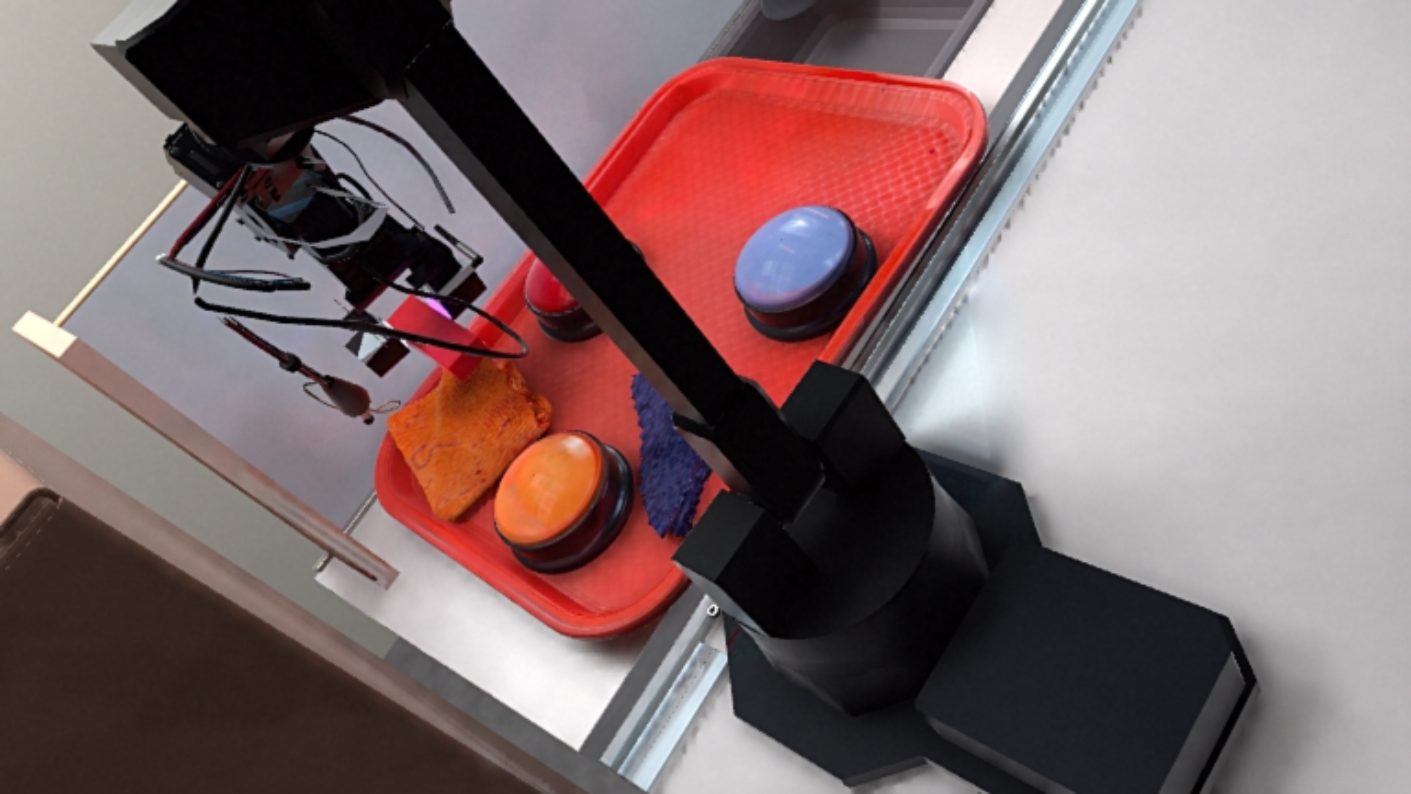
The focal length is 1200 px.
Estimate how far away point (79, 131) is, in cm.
134.1
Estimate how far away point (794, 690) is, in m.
0.530
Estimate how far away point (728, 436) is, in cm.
42.4
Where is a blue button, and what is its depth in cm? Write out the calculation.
Position in the image: (829, 276)
Edges: (751, 325), (854, 222)
Span in pixels = √((854 - 751)² + (325 - 222)²) = 146 px
True span ≈ 8.0 cm
Depth = focal length × true span / span in pixels = 1200 × 8.0 / 146 = 65.8 cm
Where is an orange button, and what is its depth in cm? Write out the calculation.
Position in the image: (548, 495)
Edges: (512, 553), (617, 448)
Span in pixels = √((617 - 512)² + (553 - 448)²) = 148 px
True span ≈ 8.1 cm
Depth = focal length × true span / span in pixels = 1200 × 8.1 / 148 = 65.7 cm
